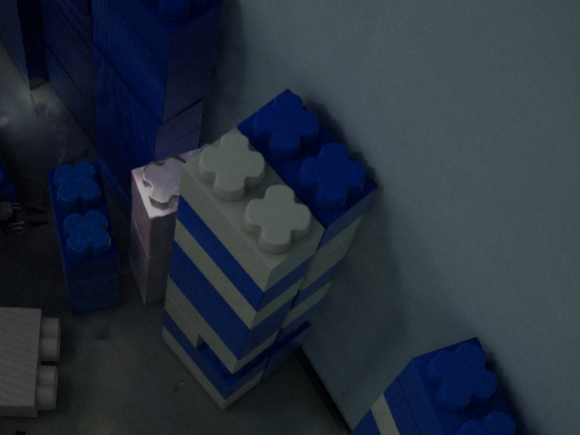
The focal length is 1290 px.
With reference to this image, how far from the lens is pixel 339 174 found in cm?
270.6

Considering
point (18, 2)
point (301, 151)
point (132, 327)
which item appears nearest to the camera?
point (301, 151)

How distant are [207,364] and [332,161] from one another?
1170 mm

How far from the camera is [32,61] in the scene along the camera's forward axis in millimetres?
4083

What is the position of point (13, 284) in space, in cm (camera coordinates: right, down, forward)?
(-85.9, 20.9, 399.7)

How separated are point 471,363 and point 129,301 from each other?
1.672 meters

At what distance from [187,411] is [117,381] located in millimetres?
232

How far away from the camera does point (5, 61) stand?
14.003ft

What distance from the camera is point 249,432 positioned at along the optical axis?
392.1 centimetres

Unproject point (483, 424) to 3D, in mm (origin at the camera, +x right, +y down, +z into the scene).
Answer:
(384, 410, 2552)

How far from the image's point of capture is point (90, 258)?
357.5cm

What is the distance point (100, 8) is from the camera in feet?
10.166

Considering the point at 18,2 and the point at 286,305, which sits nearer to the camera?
the point at 286,305

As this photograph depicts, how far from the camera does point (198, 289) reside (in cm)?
326.3

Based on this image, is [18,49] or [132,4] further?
[18,49]

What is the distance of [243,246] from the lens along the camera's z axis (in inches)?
107.39

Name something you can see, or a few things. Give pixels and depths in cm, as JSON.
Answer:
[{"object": "blue block", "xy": [97, 242], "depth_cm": 353.6}, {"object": "white block", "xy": [27, 342], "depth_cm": 378.6}]

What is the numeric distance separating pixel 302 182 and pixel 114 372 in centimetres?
145.4
